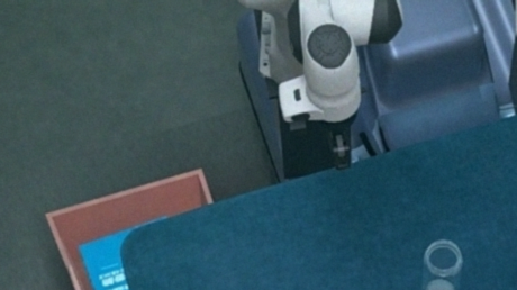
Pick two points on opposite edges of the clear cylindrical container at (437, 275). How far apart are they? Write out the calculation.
True size ≈ 6.7 cm
Edge pixels: (422, 274), (460, 277)
Size in the image = √((460 - 422)² + (277 - 274)²) = 38 px
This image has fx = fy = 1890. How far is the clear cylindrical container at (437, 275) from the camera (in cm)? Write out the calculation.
Distance from the camera = focal length · true size / size in the image = 1890 · 6.7 / 38 = 333.2 cm
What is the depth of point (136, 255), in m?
3.473
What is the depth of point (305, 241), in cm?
348.4
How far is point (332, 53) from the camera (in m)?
2.919
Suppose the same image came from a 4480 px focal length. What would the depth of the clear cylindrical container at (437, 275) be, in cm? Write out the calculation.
Distance from the camera = focal length · true size / size in the image = 4480 · 6.7 / 38 = 789.9 cm
